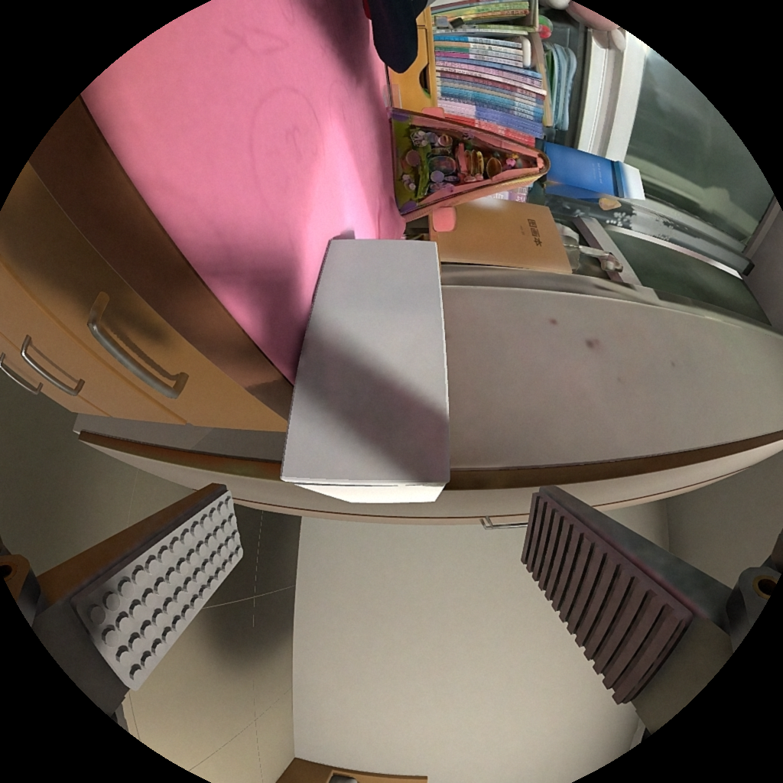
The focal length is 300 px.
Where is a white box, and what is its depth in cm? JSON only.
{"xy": [387, 288], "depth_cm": 11.4}
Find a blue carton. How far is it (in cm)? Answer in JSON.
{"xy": [579, 180], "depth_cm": 42.5}
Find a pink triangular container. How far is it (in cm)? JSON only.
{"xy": [451, 154], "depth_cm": 33.7}
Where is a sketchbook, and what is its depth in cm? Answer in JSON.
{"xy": [512, 220], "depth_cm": 45.8}
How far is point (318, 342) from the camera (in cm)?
10.2
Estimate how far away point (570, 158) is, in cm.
40.8
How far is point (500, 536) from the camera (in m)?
1.609
